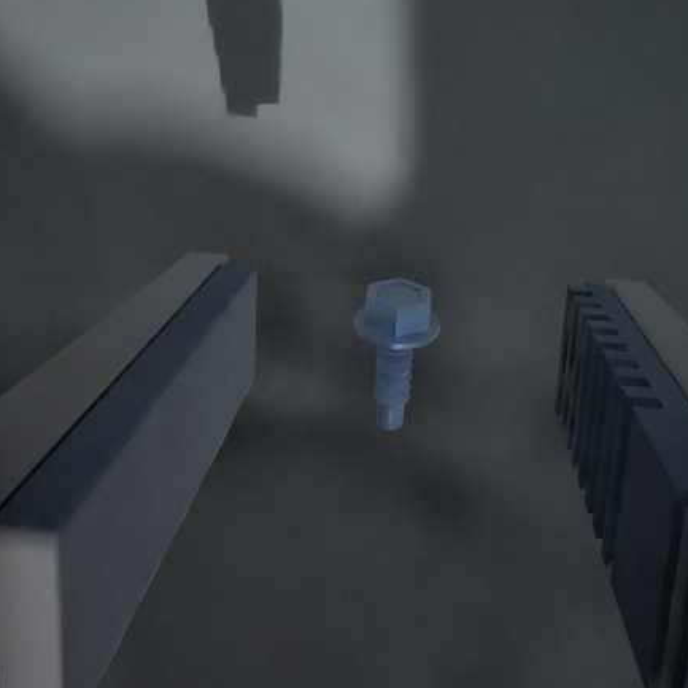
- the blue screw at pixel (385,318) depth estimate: 4.9 inches
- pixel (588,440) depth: 3.1 inches
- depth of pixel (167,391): 2.6 inches
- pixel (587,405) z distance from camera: 3.1 inches
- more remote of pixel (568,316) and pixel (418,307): pixel (418,307)
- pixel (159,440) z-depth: 2.5 inches
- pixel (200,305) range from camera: 3.2 inches
